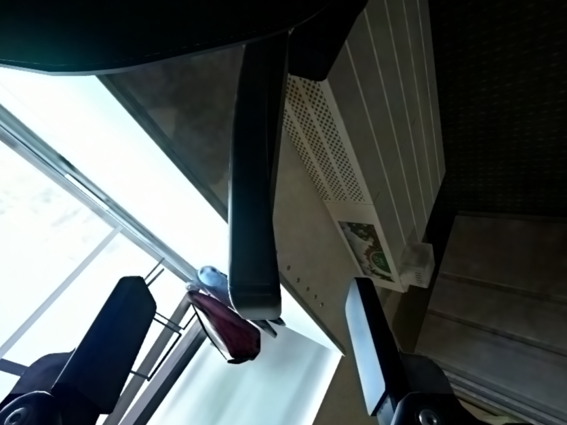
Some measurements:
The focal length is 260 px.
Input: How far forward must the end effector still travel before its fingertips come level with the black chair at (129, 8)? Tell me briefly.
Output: That'd be 7.2 centimeters.
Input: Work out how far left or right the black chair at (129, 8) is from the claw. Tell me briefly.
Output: Looks like 5.3 centimeters left.
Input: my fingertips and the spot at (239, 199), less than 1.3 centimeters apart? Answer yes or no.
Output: No.
